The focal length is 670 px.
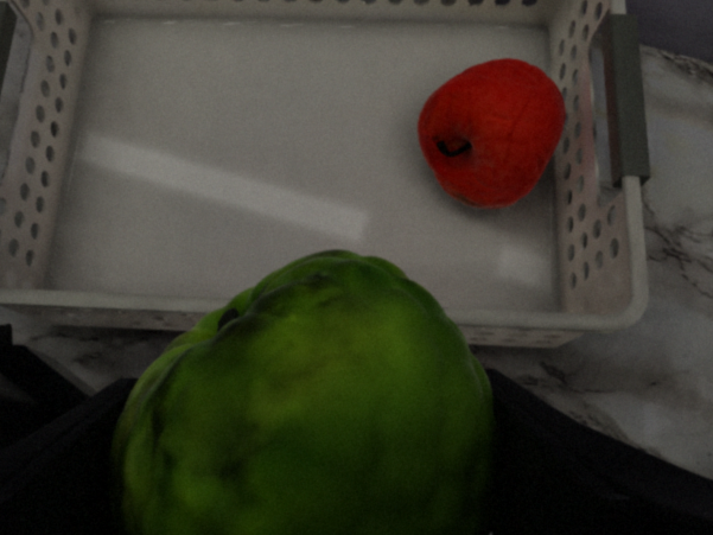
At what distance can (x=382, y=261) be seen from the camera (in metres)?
0.13

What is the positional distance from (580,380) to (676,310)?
0.06 meters

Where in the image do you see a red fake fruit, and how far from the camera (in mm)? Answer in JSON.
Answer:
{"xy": [482, 134], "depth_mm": 307}

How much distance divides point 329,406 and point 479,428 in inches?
1.19

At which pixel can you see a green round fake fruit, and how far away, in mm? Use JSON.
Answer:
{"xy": [298, 498], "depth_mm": 95}

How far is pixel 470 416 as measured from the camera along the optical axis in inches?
4.44

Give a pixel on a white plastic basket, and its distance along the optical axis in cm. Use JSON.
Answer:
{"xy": [263, 101], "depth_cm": 38.5}

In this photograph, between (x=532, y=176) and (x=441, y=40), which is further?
(x=441, y=40)

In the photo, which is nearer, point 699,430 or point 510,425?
point 510,425

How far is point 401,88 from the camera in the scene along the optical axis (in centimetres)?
38.8

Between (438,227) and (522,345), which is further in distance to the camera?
(438,227)

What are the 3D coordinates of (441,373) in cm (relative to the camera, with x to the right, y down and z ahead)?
(1.4, 1.7, 11.1)

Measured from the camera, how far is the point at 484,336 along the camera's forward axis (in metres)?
0.31

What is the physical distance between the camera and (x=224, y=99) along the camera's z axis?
0.39m

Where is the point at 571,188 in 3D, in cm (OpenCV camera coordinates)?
(10.7, -4.0, 34.3)

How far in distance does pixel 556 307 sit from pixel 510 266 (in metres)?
0.03

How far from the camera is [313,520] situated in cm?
9.5

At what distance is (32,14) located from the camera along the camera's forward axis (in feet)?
1.10

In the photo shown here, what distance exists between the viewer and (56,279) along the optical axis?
0.35 metres

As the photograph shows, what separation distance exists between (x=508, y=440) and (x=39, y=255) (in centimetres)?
29.7
